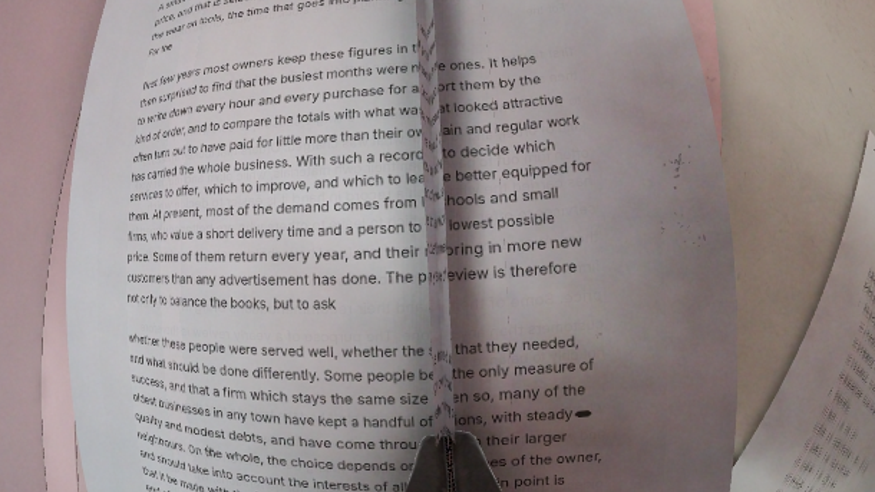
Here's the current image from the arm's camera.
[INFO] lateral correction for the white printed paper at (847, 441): 23 cm right.
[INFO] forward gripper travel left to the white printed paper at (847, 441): 3 cm.
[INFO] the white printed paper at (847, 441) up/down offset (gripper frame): 10 cm down.
